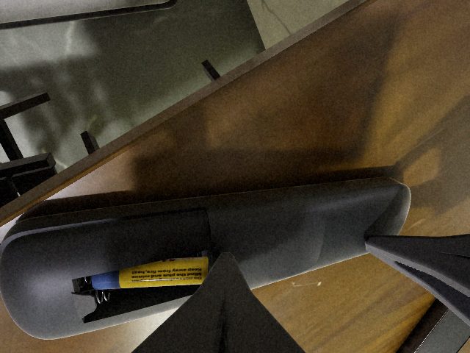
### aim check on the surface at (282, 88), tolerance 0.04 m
No.

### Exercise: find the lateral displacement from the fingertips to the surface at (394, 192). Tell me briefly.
0.089 m right, roughly.

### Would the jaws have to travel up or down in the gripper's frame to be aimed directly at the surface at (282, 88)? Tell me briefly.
You'd move up.

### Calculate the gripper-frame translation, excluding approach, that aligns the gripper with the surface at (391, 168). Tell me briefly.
Just 0.095 m right and 0.015 m up.

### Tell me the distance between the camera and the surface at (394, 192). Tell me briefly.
0.153 m or so.

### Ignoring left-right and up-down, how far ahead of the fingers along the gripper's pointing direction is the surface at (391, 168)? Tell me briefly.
About 0.065 m along the axis.

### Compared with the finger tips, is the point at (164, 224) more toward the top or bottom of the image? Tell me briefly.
The point at (164, 224) is nearer the top of the image than the finger tips.

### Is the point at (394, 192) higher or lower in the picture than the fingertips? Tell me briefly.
In the picture, the point at (394, 192) appears higher than the fingertips.

